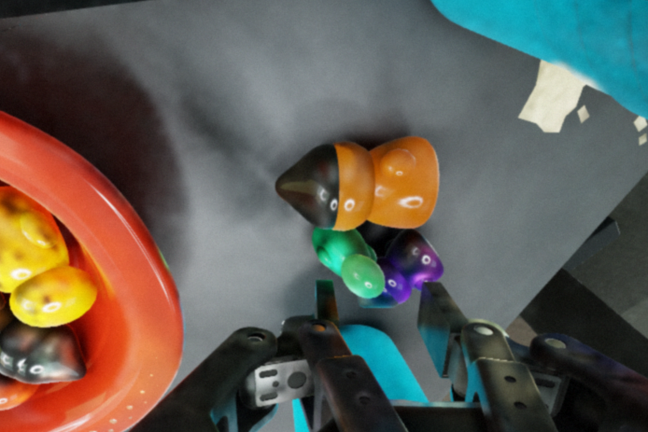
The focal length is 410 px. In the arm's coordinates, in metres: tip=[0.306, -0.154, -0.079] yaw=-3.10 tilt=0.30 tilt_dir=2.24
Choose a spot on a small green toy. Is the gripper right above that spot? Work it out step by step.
Small green toy: at (341, 251)
Spot straight below the gripper: (371, 295)
Offset right in the image ≈ -0.010 m
Offset up in the image ≈ 0.013 m
Image right, in the arm's axes = (cos(yaw), sin(yaw)) = (cos(-3.10), sin(-3.10)) = (-0.999, -0.042)
Image up, in the arm's axes = (-sin(yaw), cos(yaw)) = (0.042, -0.999)
Move = offset right × image right + offset up × image up = -0.010 × (-0.999, -0.042) + 0.013 × (0.042, -0.999) = (0.011, -0.013) m
New position = tip + move = (0.306, -0.154) + (0.011, -0.013) = (0.317, -0.167) m
Length of the move = √(0.011² + (-0.013)²) = 0.017 m
Lined up (within 0.02 m)? 0.017 < 0.02, so yes
